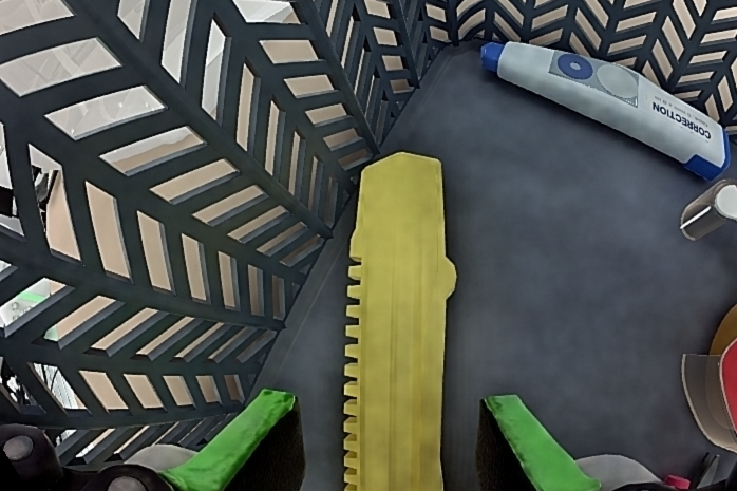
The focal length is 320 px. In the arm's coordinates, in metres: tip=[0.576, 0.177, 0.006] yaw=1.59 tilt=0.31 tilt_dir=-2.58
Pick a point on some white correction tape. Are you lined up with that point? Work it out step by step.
White correction tape: at (671, 125)
Where the gripper would land: (396, 429)
Offset right in the picture ≈ 0.097 m
Offset up in the picture ≈ 0.084 m
Picture right, in the arm's axes = (cos(yaw), sin(yaw)) = (cos(1.59), sin(1.59)) = (-0.019, 1.000)
Picture up, in the arm's axes = (-sin(yaw), cos(yaw)) = (-1.000, -0.019)
Move = offset right × picture right + offset up × picture up = 0.097 × (-0.019, 1.000) + 0.084 × (-1.000, -0.019) = (-0.086, 0.095) m
Goal = tip + move = (0.576, 0.177) + (-0.086, 0.095) = (0.490, 0.272) m
Distance to move = √((-0.086)² + 0.095²) = 0.128 m
Lined up (within 0.02 m)? 0.128 ≥ 0.02, so no
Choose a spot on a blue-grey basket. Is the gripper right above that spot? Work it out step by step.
Blue-grey basket: at (567, 214)
Where the gripper would land: (396, 429)
Offset right in the picture ≈ 0.053 m
Offset up in the picture ≈ 0.060 m
Picture right, in the arm's axes = (cos(yaw), sin(yaw)) = (cos(1.59), sin(1.59)) = (-0.019, 1.000)
Picture up, in the arm's axes = (-sin(yaw), cos(yaw)) = (-1.000, -0.019)
Move = offset right × picture right + offset up × picture up = 0.053 × (-0.019, 1.000) + 0.060 × (-1.000, -0.019) = (-0.061, 0.052) m
Goal = tip + move = (0.576, 0.177) + (-0.061, 0.052) = (0.515, 0.229) m
Distance to move = √((-0.061)² + 0.052²) = 0.080 m
Lined up (within 0.02 m)? 0.080 ≥ 0.02, so no
